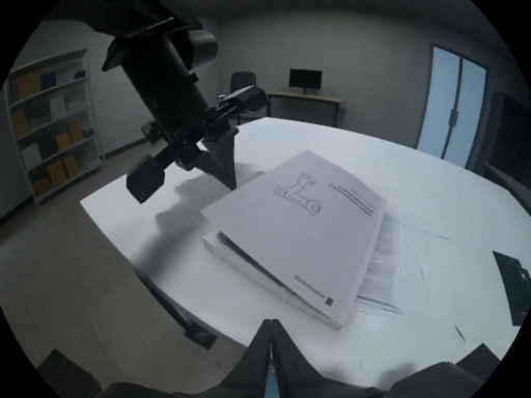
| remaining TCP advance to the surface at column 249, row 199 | 102 millimetres |
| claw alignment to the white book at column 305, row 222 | right: 36 millimetres, up: 40 millimetres |
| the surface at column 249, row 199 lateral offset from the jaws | left: 19 millimetres |
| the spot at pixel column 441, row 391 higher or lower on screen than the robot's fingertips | lower |
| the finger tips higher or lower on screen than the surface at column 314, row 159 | lower |
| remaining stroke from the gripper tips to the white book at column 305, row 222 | 92 millimetres |
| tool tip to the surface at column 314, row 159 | 245 millimetres |
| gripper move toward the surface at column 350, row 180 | right: 120 millimetres, up: 74 millimetres, forward: 178 millimetres |
